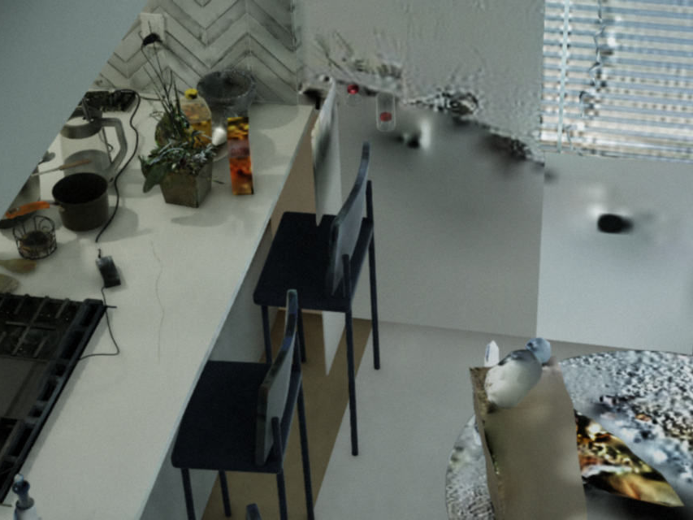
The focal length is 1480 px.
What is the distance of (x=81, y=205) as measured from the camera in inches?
173.38

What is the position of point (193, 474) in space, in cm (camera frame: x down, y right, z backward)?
(67.2, -47.7, -463.2)

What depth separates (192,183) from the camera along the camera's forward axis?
448.2 centimetres

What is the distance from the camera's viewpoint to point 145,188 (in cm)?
446.6

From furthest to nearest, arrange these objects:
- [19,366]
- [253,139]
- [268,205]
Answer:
[253,139], [268,205], [19,366]

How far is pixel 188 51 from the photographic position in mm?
4969

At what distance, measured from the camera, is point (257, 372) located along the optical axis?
170.00 inches

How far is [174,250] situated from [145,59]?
3.050 feet

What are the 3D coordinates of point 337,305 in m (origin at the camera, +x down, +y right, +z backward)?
(0.139, -0.028, -4.568)

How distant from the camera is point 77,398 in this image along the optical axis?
12.775 ft

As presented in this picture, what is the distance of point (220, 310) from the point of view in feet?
13.638

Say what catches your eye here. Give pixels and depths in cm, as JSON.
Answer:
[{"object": "small saucepan", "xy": [81, 192], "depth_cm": 456.5}, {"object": "potted plant", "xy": [179, 180], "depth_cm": 449.1}, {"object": "bar stool", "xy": [232, 397], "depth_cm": 423.7}]

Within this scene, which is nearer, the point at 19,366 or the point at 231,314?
the point at 19,366

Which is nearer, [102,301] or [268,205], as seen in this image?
[102,301]

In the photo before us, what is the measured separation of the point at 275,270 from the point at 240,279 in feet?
1.413

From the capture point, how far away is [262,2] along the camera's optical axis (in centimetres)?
479.1

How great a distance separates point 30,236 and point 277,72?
104.8cm

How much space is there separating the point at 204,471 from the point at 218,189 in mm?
909
